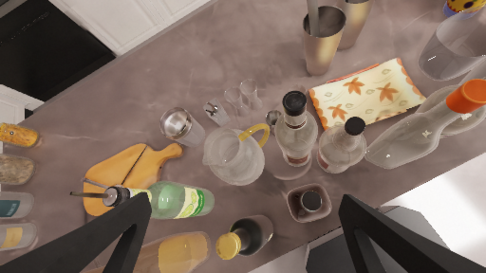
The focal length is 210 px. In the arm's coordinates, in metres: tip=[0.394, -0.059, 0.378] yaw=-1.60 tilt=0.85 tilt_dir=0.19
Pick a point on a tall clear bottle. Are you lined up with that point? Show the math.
Tall clear bottle: at (407, 144)
Spot straight below the gripper: (288, 206)
Error right in the image ~ 0.212 m
Error up in the image ~ 0.099 m
Image right, in the arm's axes = (cos(yaw), sin(yaw)) = (cos(-1.60), sin(-1.60)) = (-0.029, -1.000)
Image up, in the arm's axes = (-sin(yaw), cos(yaw)) = (1.000, -0.029)
Move = error right * image right + error up * image up = 0.212 * (-0.029, -1.000) + 0.099 * (1.000, -0.029) = (0.093, -0.215) m
Goal = tip + move = (0.394, -0.059) + (0.093, -0.215) = (0.487, -0.274) m
Length of the move = sqrt(0.093**2 + (-0.215)**2) = 0.234 m
Lined up (within 0.02 m)? 0.234 >= 0.02, so no
